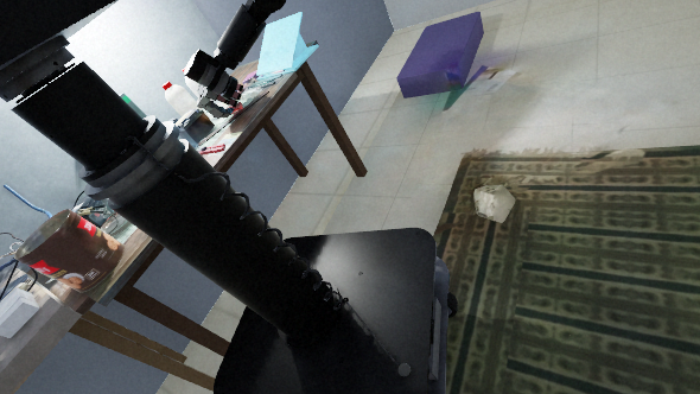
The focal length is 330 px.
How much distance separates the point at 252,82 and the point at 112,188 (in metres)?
1.095

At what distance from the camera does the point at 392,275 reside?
0.884 metres

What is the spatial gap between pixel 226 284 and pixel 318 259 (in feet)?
1.327

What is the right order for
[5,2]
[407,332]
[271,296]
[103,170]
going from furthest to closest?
[407,332] > [271,296] > [103,170] > [5,2]

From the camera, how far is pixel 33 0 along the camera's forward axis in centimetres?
37.9

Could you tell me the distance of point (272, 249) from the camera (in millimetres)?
698

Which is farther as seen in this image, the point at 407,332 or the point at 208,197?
the point at 407,332

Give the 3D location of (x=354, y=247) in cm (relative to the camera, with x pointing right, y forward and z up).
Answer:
(1.1, 101.0, -15.6)

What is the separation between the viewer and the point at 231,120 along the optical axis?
1221 mm

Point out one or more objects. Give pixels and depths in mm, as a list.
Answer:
- brown biscuit tin [86,258]: 802 mm
- white box [0,321]: 771 mm

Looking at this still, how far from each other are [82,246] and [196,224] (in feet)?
1.537

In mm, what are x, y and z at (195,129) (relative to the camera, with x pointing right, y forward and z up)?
(-584, 1210, 251)

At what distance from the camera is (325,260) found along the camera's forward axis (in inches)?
40.32

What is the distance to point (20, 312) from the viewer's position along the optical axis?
30.91 inches

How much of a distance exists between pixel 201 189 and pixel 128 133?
13.5 centimetres

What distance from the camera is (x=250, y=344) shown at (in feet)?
3.055

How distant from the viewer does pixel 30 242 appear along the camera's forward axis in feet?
2.699

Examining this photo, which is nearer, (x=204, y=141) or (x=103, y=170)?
(x=103, y=170)
